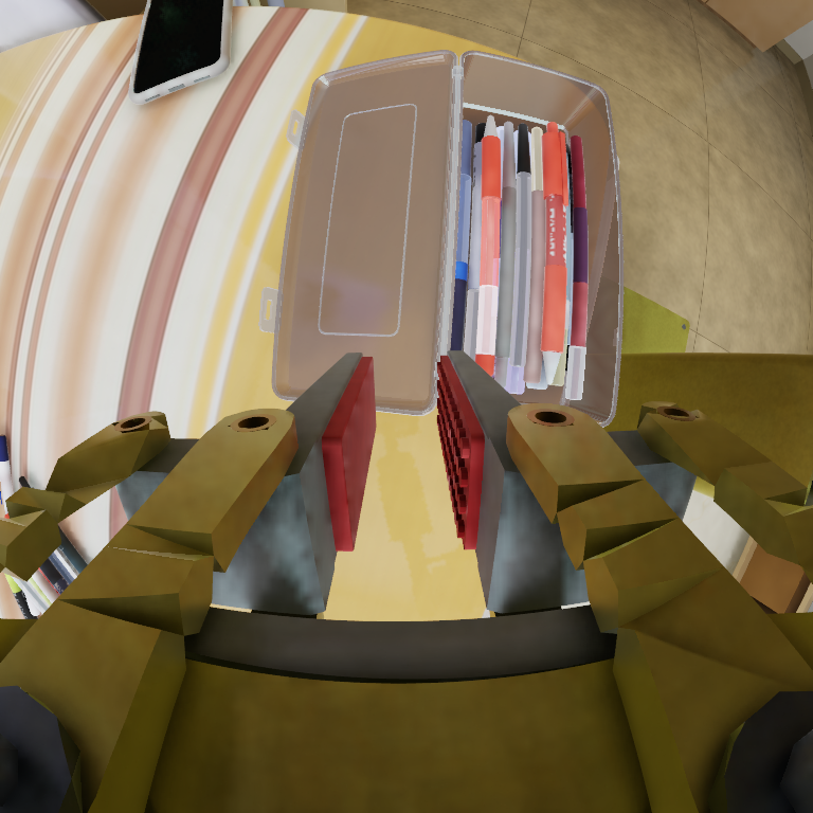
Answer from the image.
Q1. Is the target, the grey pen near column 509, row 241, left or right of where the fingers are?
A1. Going by the photo, right.

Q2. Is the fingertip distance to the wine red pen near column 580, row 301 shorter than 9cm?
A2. Nope.

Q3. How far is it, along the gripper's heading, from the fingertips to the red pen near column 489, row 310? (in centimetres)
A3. Looks like 8.2cm.

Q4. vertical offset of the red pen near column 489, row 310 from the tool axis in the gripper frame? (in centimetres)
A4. Go 1.6cm up.

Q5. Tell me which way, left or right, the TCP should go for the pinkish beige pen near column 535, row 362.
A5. Right for the pinkish beige pen near column 535, row 362.

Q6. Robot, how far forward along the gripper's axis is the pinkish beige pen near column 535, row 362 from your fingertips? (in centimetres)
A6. Still 7.9cm.

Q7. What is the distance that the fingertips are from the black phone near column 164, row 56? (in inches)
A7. Around 11.2in, I'd say.

